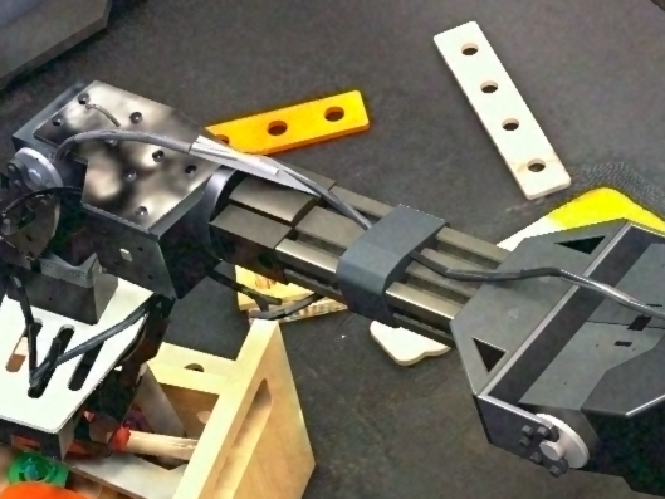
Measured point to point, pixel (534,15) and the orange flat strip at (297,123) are 0.17 m apart.
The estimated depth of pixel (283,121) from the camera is 1.60 m.
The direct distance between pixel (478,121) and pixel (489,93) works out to 0.02 m.
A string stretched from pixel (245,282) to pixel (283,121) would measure 0.14 m.
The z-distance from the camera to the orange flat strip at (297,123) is 1.59 m.
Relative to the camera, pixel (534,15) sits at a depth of 1.63 m.
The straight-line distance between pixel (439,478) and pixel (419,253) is 0.41 m.
